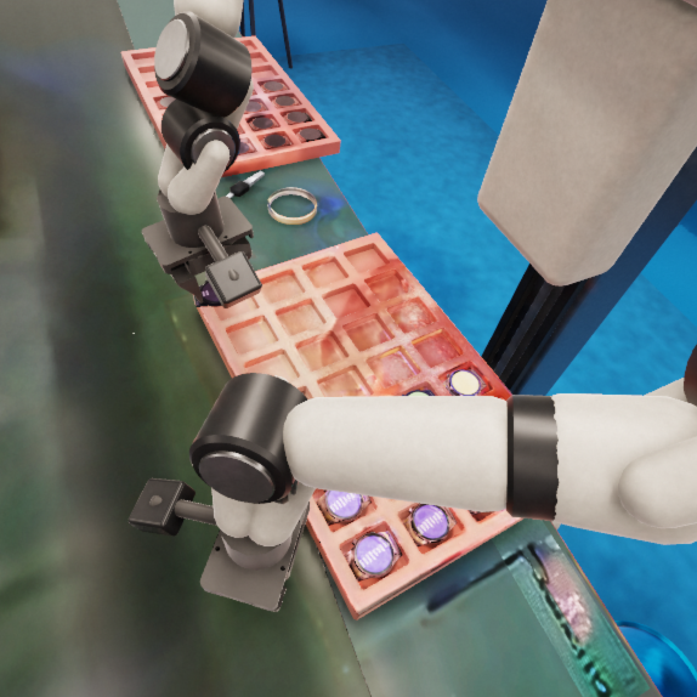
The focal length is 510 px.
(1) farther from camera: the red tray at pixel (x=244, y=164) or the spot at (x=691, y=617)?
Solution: spot at (x=691, y=617)
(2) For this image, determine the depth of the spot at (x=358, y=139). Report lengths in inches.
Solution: 91.6
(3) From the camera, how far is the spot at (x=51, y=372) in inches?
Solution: 24.9
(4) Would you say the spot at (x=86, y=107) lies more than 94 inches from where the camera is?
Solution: No.
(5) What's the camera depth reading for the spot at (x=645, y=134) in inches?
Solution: 16.6
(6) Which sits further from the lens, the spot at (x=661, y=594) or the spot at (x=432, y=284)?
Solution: spot at (x=432, y=284)
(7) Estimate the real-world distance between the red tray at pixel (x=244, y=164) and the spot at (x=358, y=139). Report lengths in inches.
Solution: 62.7
